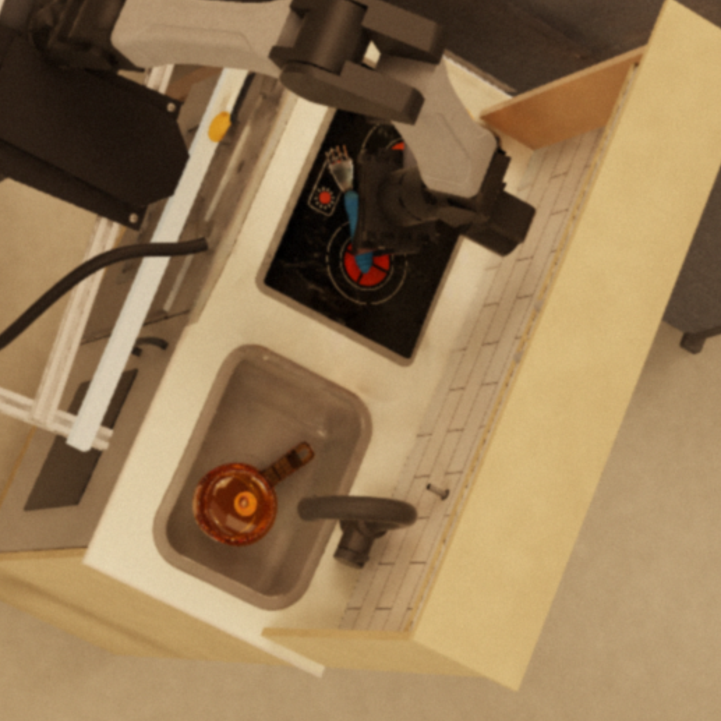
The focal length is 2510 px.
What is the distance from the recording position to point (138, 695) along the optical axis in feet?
10.503

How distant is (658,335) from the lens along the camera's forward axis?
356.0cm

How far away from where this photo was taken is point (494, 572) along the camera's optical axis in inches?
85.81

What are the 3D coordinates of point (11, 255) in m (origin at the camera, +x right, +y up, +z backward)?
(-0.443, 0.133, -3.183)

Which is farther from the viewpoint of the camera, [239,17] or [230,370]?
[230,370]

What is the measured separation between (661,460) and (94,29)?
1468mm

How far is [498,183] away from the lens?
2.382 meters

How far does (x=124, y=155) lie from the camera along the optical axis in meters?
2.454

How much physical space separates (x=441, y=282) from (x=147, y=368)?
32.4 centimetres

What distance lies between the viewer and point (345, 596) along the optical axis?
8.498 ft

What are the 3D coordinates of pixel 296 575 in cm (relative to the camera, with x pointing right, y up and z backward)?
(-6.6, -22.0, -257.7)

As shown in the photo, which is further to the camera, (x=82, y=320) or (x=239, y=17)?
(x=82, y=320)

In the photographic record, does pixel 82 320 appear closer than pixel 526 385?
No

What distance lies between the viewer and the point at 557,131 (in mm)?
2649

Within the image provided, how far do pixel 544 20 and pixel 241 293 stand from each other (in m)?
0.545

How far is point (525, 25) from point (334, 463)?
60.0 cm

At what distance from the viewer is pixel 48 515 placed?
2.704 metres
